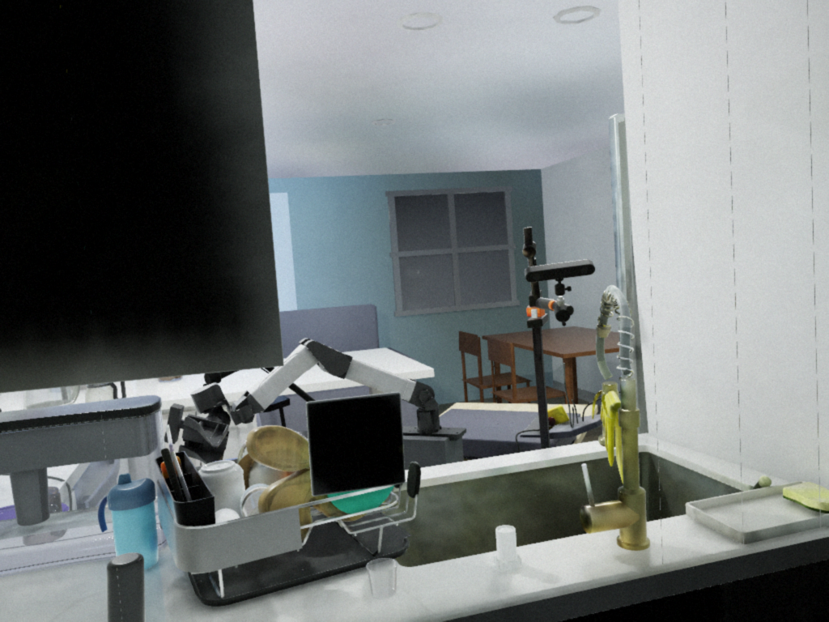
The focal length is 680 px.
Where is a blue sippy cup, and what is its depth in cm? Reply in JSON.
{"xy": [129, 498], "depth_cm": 109.5}
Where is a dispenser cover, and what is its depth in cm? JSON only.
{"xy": [138, 410], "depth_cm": 116.0}
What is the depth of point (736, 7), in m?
1.302
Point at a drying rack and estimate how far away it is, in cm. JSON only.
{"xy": [273, 571], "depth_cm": 106.5}
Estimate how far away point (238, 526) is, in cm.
95.5
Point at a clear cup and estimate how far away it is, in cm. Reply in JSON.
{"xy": [387, 569], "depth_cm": 99.6}
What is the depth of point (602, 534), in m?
1.130
